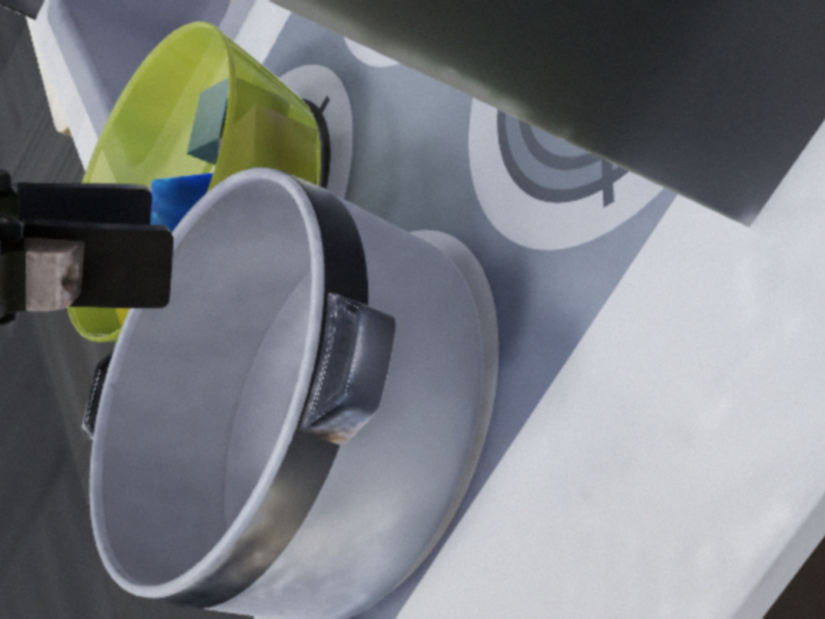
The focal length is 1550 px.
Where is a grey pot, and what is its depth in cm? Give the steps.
Location: (294, 397)
Endpoints: (184, 607), (385, 220)
Apparent size = sqrt((385 - 184)^2 + (607 - 220)^2) = 436 px
Real size: about 11.7 cm
Depth = focal length * real size / apparent size = 1550 * 11.7 / 436 = 41.6 cm
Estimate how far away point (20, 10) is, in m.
0.896
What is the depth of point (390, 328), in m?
0.380
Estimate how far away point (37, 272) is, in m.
0.391
